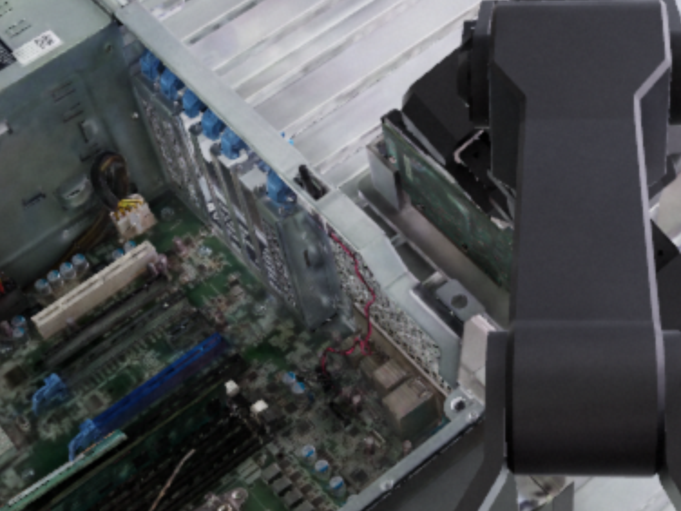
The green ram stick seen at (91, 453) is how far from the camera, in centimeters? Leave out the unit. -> 78.4
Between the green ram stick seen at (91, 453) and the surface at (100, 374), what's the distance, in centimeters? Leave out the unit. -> 6.3
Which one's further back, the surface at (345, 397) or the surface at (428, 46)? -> surface at (428, 46)
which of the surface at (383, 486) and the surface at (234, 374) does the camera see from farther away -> surface at (234, 374)
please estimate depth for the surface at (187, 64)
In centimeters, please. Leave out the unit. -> 75.9
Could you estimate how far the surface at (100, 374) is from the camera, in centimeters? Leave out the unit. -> 83.1
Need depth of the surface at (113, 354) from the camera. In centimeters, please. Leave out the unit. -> 83.3
